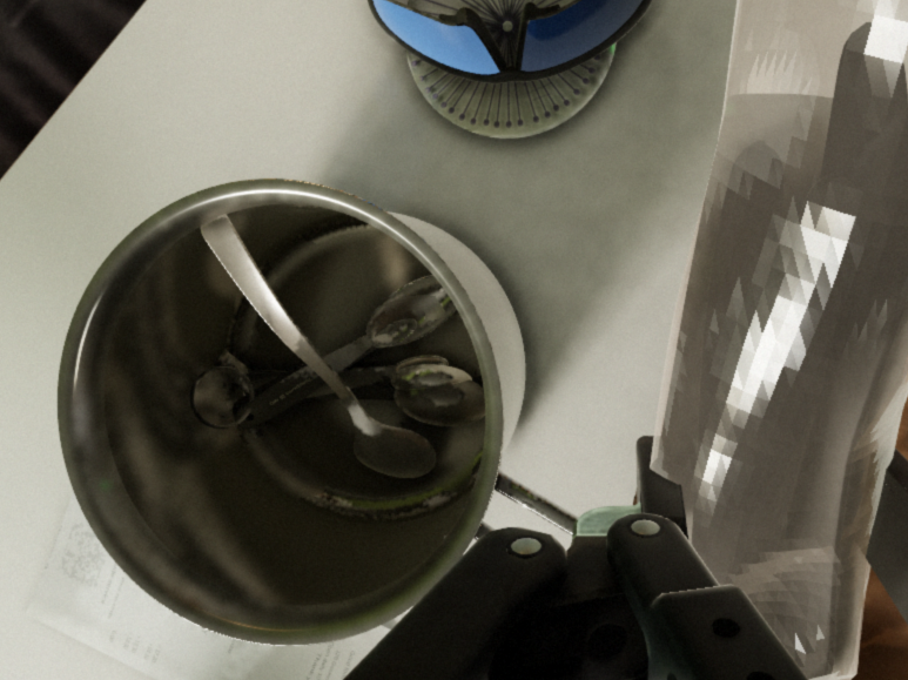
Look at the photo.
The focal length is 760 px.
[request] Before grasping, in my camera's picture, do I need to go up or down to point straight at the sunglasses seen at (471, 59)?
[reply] Up
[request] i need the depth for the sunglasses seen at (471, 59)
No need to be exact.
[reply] 0.34 meters
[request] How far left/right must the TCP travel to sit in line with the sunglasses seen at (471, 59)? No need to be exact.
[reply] 0.09 meters to the left
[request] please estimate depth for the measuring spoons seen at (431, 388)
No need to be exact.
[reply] 0.36 meters
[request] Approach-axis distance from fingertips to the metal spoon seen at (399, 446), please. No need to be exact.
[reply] 0.17 meters
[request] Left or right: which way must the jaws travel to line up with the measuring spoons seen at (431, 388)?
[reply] Left
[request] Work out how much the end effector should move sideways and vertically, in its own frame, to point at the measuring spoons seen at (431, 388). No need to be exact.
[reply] 0.11 meters to the left, 0.05 meters down
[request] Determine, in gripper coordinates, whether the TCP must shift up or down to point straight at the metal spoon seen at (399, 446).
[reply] Down
